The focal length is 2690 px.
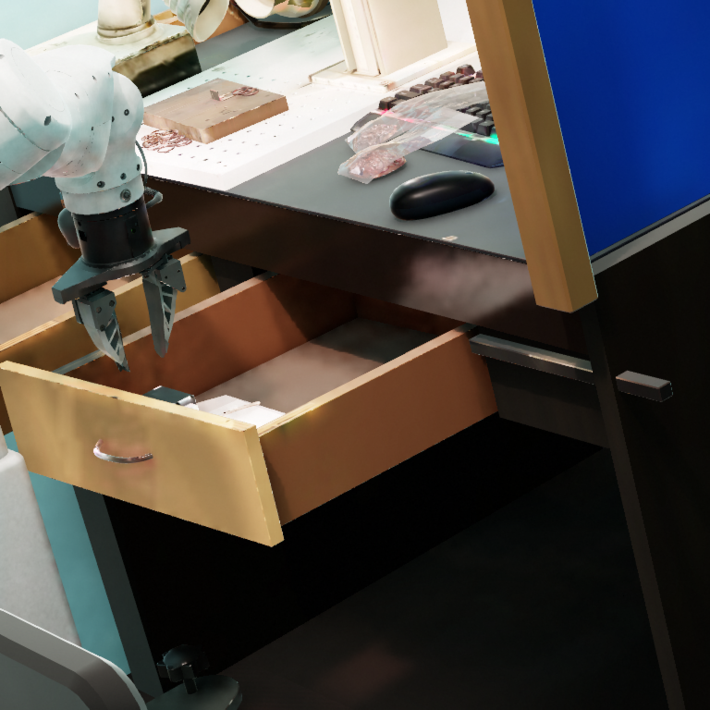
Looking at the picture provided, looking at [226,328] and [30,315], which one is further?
[30,315]

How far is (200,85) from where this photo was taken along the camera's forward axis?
3.038 m

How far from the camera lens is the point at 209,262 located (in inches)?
114.21

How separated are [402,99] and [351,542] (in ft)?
2.912

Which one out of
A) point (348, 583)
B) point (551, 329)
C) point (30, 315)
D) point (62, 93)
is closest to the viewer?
point (62, 93)

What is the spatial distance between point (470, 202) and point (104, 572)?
1.062 metres

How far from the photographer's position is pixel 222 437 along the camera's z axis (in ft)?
7.865

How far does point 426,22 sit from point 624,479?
2.446 ft

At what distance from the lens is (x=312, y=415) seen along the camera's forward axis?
7.981 feet

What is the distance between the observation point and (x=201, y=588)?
3444 mm

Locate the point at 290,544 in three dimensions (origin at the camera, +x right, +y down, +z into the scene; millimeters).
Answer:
(-84, 247, 3518)

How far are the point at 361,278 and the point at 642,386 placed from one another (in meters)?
0.400

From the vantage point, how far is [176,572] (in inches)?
134.48

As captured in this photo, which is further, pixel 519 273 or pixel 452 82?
pixel 452 82

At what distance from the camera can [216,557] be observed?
3.450 metres

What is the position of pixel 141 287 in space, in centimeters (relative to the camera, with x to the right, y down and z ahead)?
(-22.6, -7.1, 285.5)

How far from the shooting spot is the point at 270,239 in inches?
107.86
